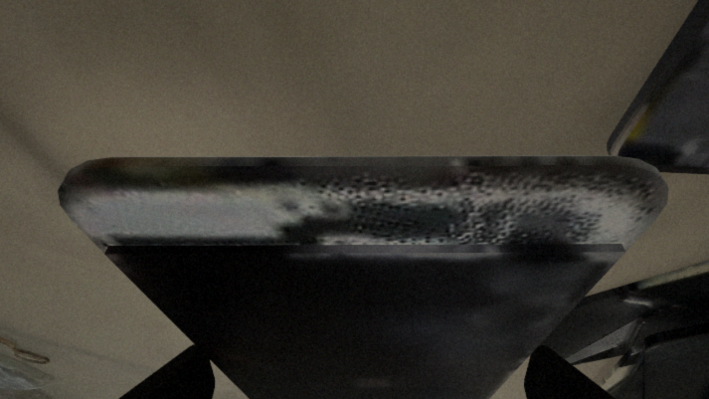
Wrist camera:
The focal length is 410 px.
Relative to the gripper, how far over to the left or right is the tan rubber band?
Close to 18.8 cm left.
